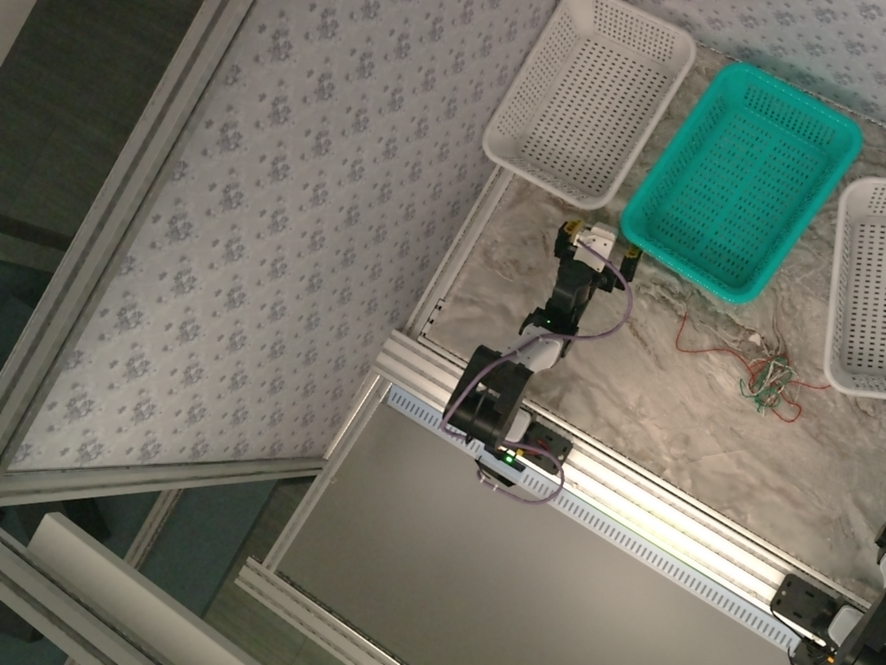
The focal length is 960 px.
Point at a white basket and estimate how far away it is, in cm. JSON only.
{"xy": [863, 384], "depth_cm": 154.4}
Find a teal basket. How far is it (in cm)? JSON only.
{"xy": [845, 132], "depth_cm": 157.7}
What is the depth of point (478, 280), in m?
1.81
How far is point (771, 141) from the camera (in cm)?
169.0
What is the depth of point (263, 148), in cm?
113.5
